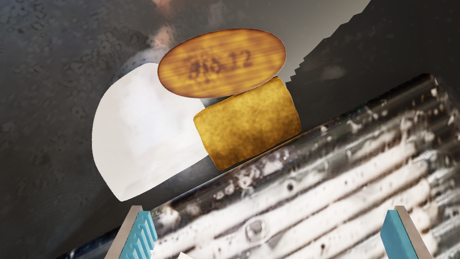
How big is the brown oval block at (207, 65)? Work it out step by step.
Real size ≈ 13.2 cm
Edges: (157, 76), (286, 50)
Size in the image = sqrt((286 - 157)^2 + (76 - 50)^2) = 132 px
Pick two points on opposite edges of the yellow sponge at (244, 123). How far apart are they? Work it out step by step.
Real size ≈ 11.0 cm
Edges: (202, 143), (293, 102)
Size in the image = sqrt((293 - 202)^2 + (143 - 102)^2) = 100 px
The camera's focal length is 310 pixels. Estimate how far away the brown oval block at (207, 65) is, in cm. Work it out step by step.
Distance from the camera = focal length * real size / size in the image = 310 * 13.2 / 132 = 31.0 cm
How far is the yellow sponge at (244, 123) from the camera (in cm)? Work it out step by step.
Distance from the camera = focal length * real size / size in the image = 310 * 11.0 / 100 = 34.1 cm
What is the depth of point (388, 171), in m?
0.285
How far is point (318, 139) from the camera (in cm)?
28.7
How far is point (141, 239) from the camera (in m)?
0.112
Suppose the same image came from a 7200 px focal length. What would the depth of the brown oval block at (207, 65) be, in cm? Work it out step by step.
Distance from the camera = focal length * real size / size in the image = 7200 * 13.2 / 132 = 720.0 cm
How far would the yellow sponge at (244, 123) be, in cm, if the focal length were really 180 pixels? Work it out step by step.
Distance from the camera = focal length * real size / size in the image = 180 * 11.0 / 100 = 19.8 cm
